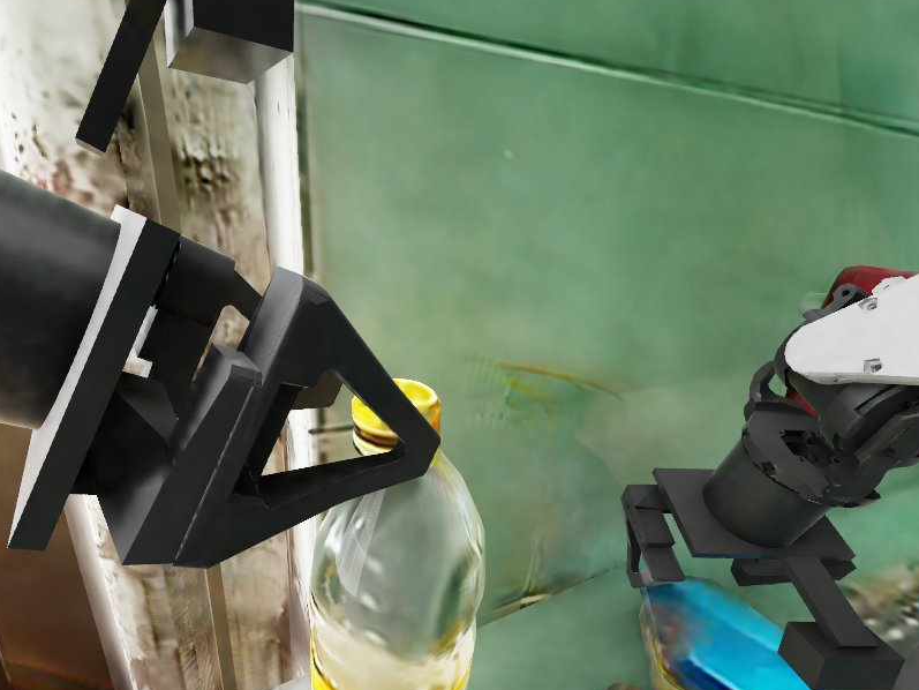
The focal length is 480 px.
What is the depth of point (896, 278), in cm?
21.9
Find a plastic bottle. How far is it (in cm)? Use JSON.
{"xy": [401, 689], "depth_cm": 19.4}
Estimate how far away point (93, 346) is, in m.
0.085
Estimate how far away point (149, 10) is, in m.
0.106
